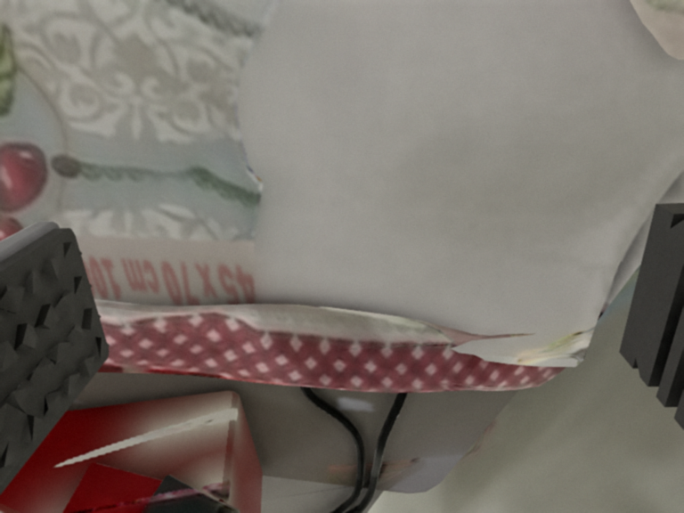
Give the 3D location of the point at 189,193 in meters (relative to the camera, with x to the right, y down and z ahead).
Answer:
(-0.057, -0.023, 0.177)

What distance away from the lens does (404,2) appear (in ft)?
0.483

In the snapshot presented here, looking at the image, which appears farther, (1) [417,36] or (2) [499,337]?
(2) [499,337]

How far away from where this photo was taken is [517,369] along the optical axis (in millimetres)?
249

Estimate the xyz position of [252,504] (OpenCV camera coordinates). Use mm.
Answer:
(-55, 153, 292)

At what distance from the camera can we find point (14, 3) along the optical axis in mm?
134

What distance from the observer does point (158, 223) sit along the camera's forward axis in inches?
7.14

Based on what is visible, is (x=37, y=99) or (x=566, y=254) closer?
(x=37, y=99)

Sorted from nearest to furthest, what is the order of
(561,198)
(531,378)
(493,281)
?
1. (561,198)
2. (493,281)
3. (531,378)

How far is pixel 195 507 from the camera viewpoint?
0.731ft

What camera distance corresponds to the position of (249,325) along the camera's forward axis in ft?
0.674

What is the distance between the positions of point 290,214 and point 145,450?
6.54 inches

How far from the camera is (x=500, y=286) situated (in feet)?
0.710

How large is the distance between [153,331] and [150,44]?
0.119 m

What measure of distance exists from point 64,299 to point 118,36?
112 millimetres

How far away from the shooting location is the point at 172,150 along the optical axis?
16.7cm

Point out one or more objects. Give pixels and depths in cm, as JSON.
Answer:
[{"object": "black iron cord", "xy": [360, 451], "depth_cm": 33.2}]

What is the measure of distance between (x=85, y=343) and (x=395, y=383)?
184mm
